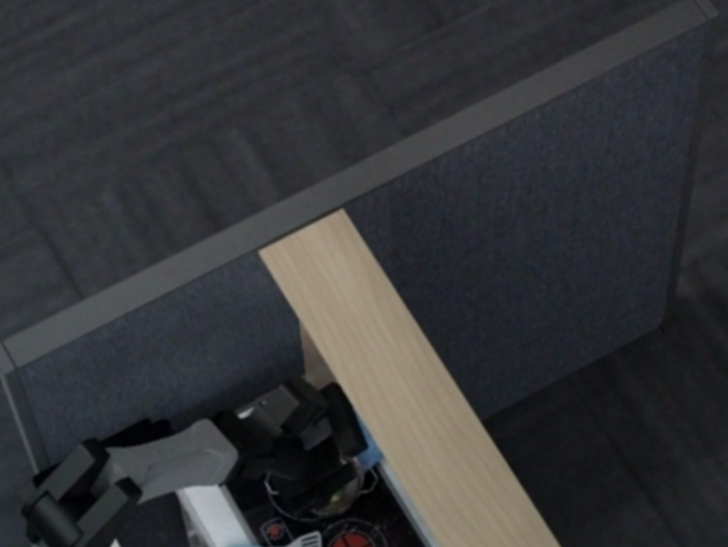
Which has the larger depth value, point (269, 122) or point (352, 413)?
Point (269, 122)
Is point (88, 208) at less than 6.5 ft from the camera?
No
Length of the straight line joining point (352, 413) and point (502, 69)? Roughly is fine.
4 ft
